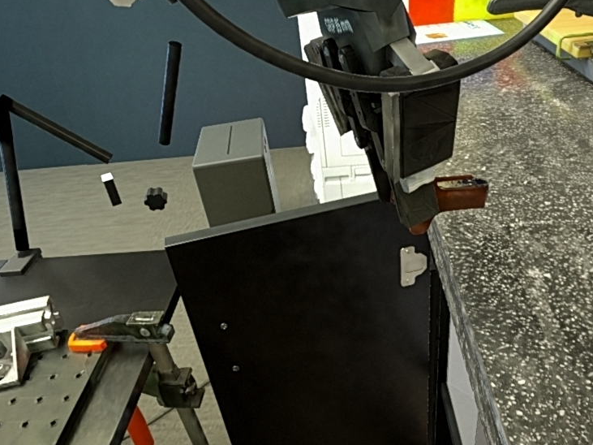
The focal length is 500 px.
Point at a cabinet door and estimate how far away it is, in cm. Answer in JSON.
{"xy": [337, 392], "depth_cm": 72.1}
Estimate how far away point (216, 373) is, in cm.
64.7
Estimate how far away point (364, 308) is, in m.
0.648
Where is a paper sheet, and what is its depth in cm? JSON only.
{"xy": [486, 30], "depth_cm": 98.4}
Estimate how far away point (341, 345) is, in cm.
67.4
